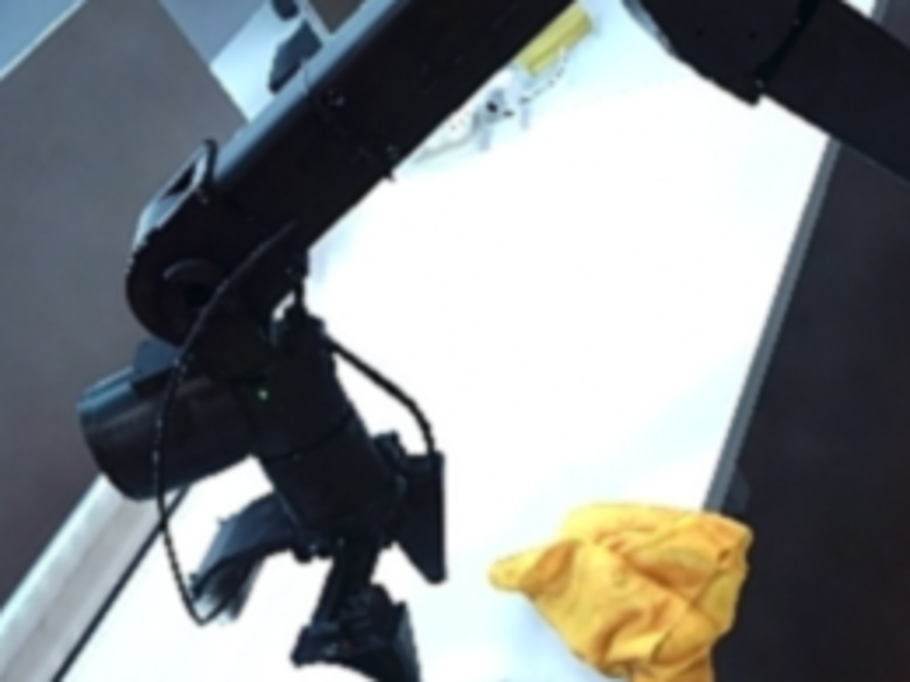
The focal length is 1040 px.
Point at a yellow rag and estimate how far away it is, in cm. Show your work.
Pixel: (645, 596)
Edge pixels: (504, 556), (730, 620)
Size in pixels = √((730 − 504)² + (620 − 556)²) = 235 px
True size ≈ 15.1 cm
Distance from the camera = focal length × true size ÷ size in pixels = 1040 × 15.1 ÷ 235 = 66.8 cm
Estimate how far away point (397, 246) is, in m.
1.172
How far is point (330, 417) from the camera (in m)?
0.511
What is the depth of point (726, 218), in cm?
91.5
